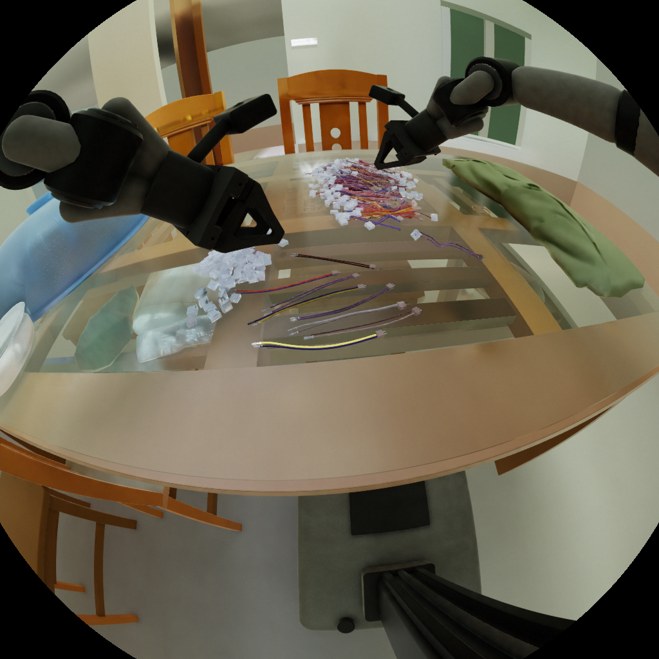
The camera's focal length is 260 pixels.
What's the depth of pixel (232, 294) in this frame? (Unit: centimeters) Round it. Return JSON.
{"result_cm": 23}
Find the real distance, not the image one, between the green cloth @ (588, 263) and the chair @ (332, 100). (Unit: centimeters) Round it. Return JSON.
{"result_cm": 83}
Say how far pixel (213, 315) is from pixel (150, 212). (Unit: centimeters) Round it. Return JSON.
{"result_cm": 10}
depth of the chair @ (332, 100)
(Unit: centimeters) Round it. Return JSON.
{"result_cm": 62}
From this vantage point, how far off is the green cloth @ (588, 263)? (Unit: centimeters) Round it. Return JSON.
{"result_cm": 22}
What's the depth of pixel (94, 160) in this frame? (Unit: centimeters) Round it. Return JSON.
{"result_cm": 8}
